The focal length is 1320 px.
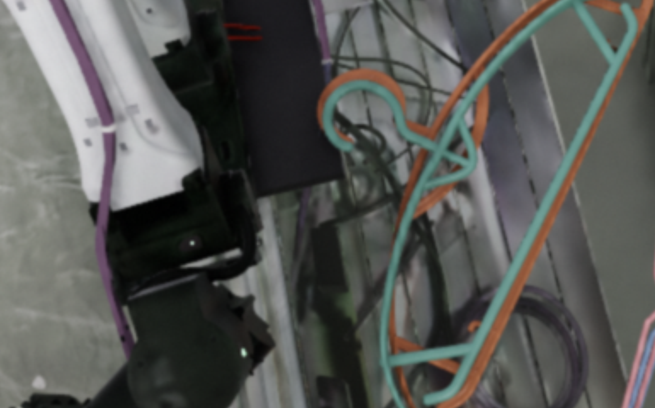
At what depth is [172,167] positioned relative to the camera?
28.06 inches

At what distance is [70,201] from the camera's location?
3.310 feet

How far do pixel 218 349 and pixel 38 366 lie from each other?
339 mm

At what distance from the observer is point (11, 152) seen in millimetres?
1031

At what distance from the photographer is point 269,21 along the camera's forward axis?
3.357 feet

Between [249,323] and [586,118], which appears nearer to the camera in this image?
[249,323]

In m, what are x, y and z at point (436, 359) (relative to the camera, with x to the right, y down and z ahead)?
(0.074, 0.105, 0.896)

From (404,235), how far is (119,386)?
0.826ft

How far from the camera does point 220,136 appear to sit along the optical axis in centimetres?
98.7

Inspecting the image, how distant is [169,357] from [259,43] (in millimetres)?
402

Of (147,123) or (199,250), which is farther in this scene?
(199,250)

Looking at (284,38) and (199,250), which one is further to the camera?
(284,38)

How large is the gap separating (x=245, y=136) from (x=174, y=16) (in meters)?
0.175

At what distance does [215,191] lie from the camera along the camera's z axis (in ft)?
2.399

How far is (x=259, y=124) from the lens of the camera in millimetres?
995

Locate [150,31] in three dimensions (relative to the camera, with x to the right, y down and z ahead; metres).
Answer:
(-0.110, -0.108, 0.831)

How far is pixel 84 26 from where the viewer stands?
654mm
